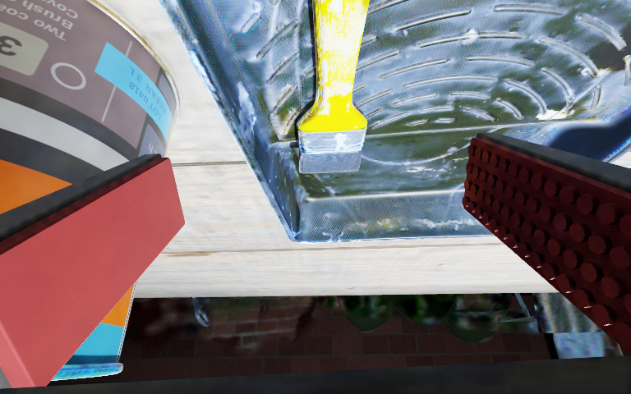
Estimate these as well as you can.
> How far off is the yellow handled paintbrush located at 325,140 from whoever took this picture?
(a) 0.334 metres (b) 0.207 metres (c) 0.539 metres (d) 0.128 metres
b
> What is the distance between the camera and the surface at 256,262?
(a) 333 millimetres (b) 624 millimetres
b
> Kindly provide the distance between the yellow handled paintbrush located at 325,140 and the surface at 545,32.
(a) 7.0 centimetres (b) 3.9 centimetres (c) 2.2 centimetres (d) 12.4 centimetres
d
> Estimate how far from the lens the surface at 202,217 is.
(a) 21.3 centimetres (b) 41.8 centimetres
b
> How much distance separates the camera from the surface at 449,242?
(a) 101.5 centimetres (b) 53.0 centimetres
b
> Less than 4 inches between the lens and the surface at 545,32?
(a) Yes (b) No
b
